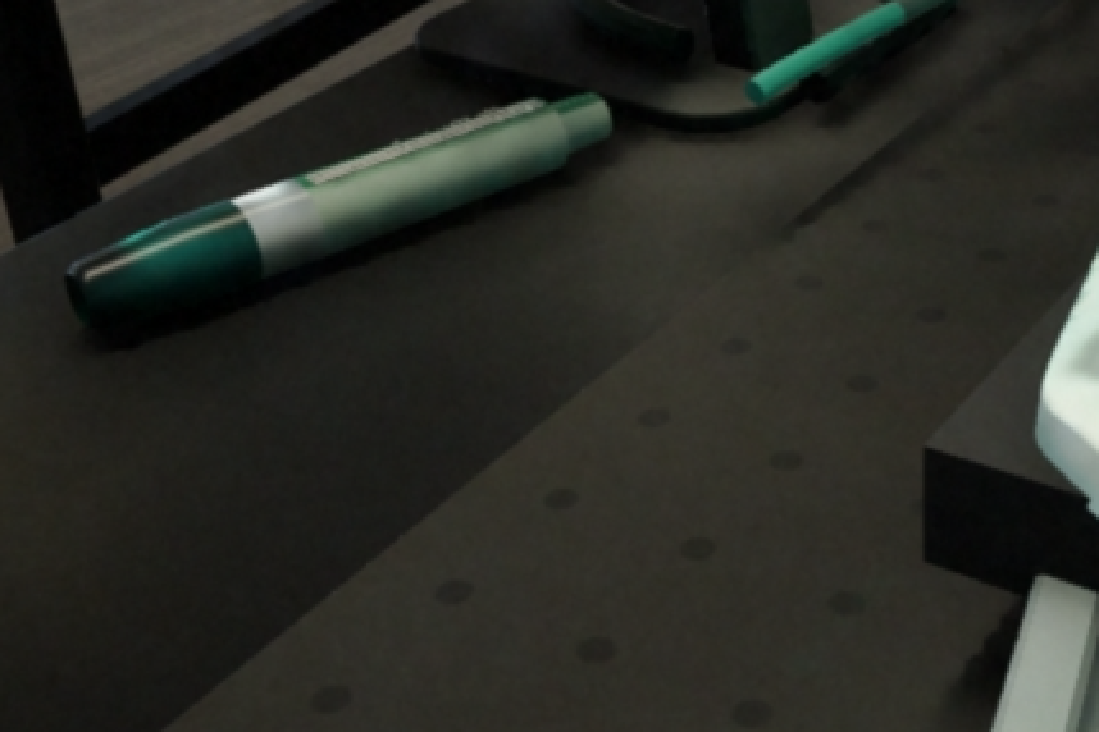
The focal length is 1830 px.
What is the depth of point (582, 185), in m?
0.409
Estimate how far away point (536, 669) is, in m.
0.249
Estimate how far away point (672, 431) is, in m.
0.299
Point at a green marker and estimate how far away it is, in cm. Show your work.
Pixel: (306, 213)
Edge pixels: (413, 138), (440, 212)
Size in pixels = √((440 - 413)² + (212 - 138)²) = 79 px
True size ≈ 1.7 cm
Distance = focal length · true size / size in pixels = 1830 · 1.7 / 79 = 39.4 cm
